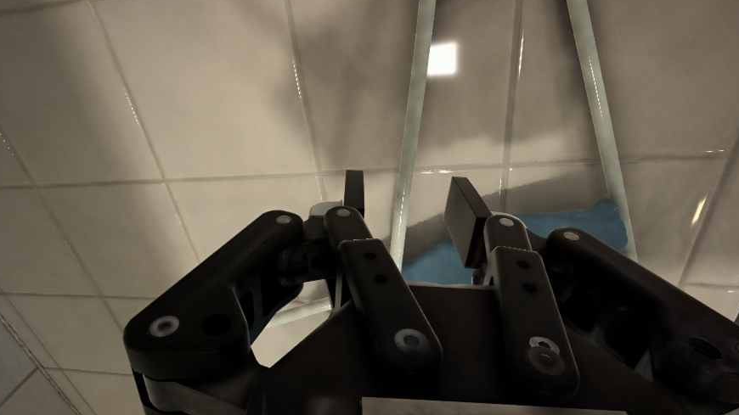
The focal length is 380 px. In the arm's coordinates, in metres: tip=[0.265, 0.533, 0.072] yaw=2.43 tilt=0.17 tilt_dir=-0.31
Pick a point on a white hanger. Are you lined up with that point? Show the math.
White hanger: at (424, 44)
Spot straight below the gripper: (407, 169)
Gap right in the image ≈ -0.001 m
Gap up in the image ≈ 0.056 m
Image right, in the arm's axes = (cos(yaw), sin(yaw)) = (cos(2.43), sin(2.43)) = (-0.757, 0.653)
Image up, in the arm's axes = (-sin(yaw), cos(yaw)) = (-0.653, -0.757)
Move = gap right × image right + gap up × image up = -0.001 × (-0.757, 0.653) + 0.056 × (-0.653, -0.757) = (-0.036, -0.043) m
Goal = tip + move = (0.265, 0.533) + (-0.036, -0.043) = (0.229, 0.490) m
Distance to move = √((-0.036)² + (-0.043)²) = 0.056 m
Lined up (within 0.02 m)? 0.056 ≥ 0.02, so no
